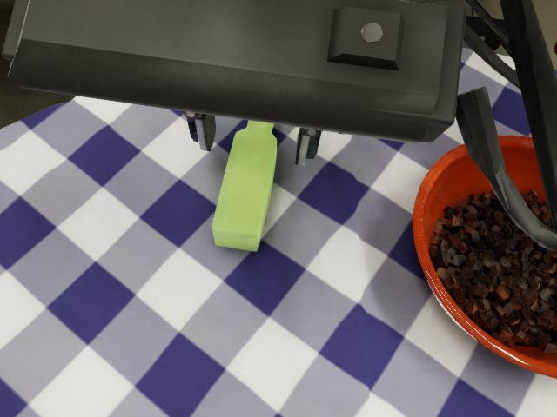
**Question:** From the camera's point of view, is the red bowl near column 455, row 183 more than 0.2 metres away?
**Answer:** yep

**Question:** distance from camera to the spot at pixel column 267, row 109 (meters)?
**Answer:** 0.132 metres

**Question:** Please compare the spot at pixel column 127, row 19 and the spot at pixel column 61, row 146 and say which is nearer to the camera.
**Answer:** the spot at pixel column 127, row 19

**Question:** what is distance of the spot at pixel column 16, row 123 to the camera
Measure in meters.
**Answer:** 0.369 metres

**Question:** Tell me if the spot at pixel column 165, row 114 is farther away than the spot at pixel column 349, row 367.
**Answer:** yep

